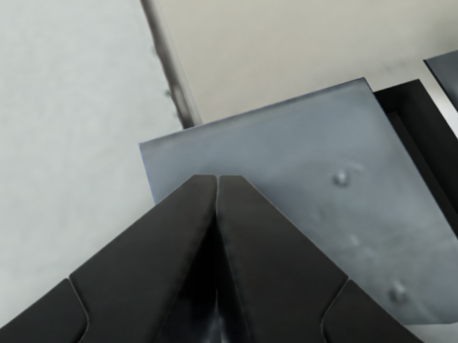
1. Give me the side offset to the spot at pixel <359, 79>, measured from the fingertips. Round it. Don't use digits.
right by three centimetres
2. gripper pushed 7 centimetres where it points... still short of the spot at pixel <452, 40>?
no
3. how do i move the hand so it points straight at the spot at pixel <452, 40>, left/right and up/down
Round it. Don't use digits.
right by five centimetres and up by two centimetres
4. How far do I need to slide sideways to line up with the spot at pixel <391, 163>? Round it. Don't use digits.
right by three centimetres
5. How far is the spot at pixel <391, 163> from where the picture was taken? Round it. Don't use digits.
eight centimetres
